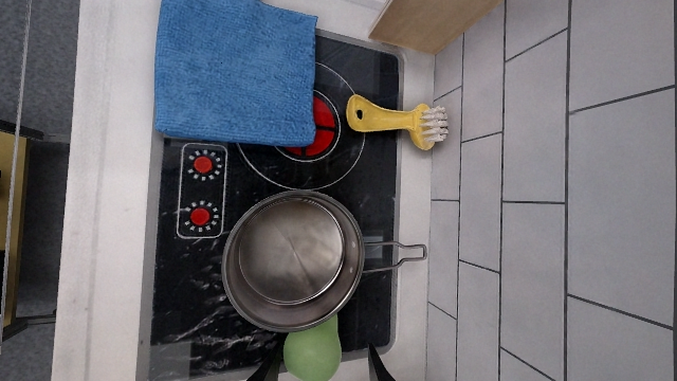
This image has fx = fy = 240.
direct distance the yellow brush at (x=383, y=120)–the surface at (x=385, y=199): 7 cm.
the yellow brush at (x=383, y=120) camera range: 21 cm.
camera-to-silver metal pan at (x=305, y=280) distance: 19 cm.
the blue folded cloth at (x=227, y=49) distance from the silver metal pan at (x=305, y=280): 18 cm.
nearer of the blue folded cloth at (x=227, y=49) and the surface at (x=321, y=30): The blue folded cloth at (x=227, y=49).
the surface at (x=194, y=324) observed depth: 17 cm.
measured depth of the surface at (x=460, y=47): 21 cm.
